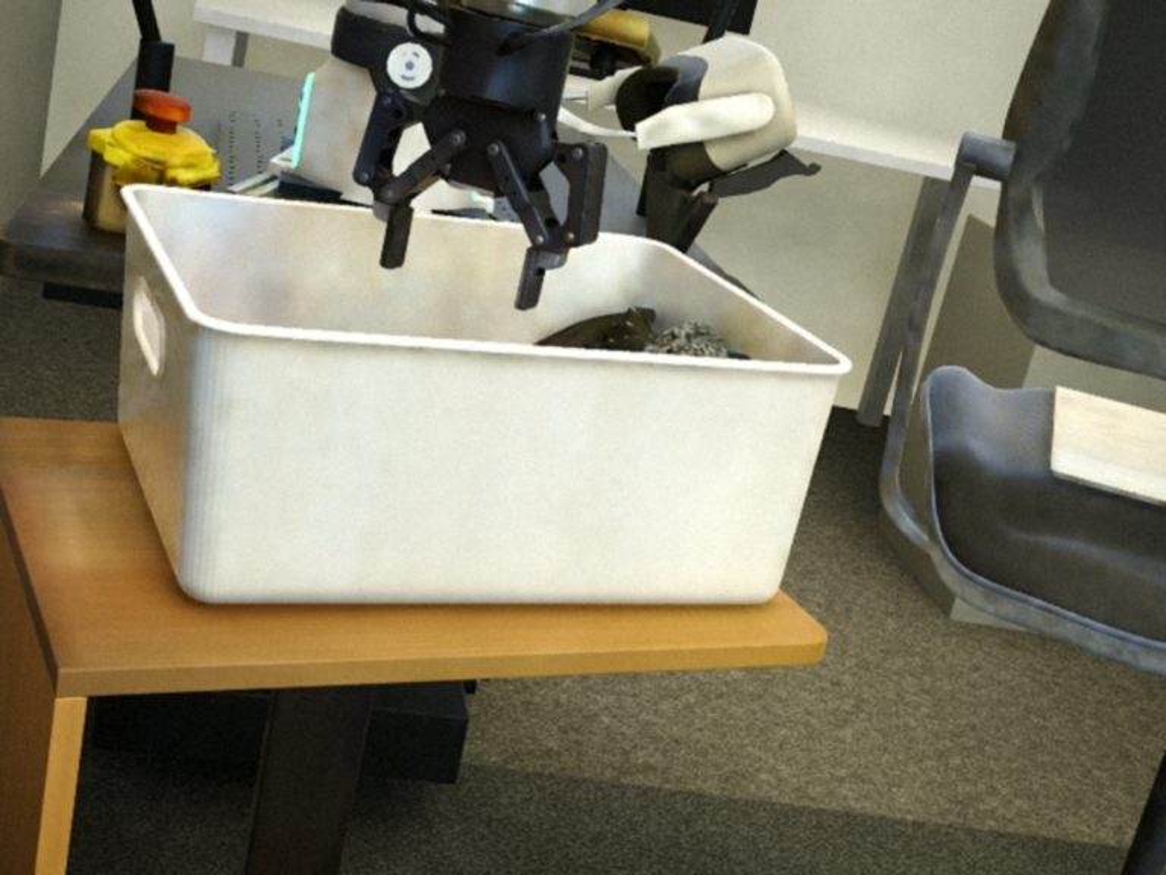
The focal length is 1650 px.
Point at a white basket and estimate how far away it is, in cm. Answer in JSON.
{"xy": [421, 465], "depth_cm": 86.5}
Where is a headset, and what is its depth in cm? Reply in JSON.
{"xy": [685, 113], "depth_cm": 130.1}
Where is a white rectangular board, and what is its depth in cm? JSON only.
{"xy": [1119, 433], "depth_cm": 126.3}
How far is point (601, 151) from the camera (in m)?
0.946
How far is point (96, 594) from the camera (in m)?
0.849
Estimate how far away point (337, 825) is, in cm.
140.6
